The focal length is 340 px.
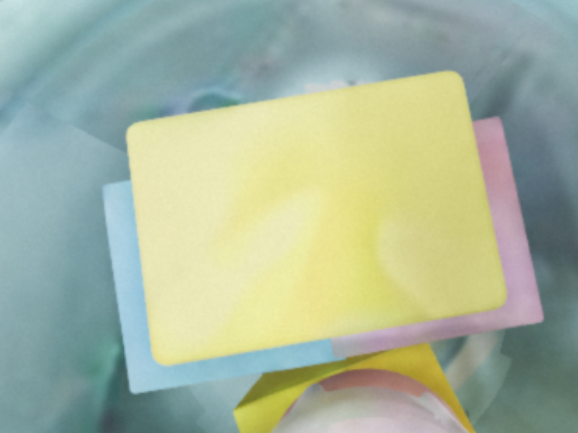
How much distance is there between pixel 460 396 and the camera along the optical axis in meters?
0.155

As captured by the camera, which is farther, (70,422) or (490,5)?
(70,422)

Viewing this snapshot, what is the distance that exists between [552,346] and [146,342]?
0.159 m

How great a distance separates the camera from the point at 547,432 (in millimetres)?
118

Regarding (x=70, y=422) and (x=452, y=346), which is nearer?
(x=70, y=422)

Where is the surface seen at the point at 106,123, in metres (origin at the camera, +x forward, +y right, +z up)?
(0.139, -0.065, 0.034)

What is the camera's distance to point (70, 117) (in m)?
0.130

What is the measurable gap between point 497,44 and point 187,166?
11.1 centimetres

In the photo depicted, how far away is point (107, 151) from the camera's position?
0.145 meters

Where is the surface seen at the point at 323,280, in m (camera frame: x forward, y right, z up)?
(0.095, 0.011, -0.018)

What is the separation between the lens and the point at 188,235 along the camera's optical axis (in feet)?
0.340

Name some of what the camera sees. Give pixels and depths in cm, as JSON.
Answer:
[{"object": "yellow block", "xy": [305, 188], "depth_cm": 9.9}]

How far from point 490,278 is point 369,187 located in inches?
1.69

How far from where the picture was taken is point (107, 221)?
0.122 metres

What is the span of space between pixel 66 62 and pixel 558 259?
0.195 metres

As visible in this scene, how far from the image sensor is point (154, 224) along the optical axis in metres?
0.106

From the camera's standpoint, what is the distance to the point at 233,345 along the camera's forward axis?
9.8 centimetres

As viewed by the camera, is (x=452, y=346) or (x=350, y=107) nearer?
(x=350, y=107)
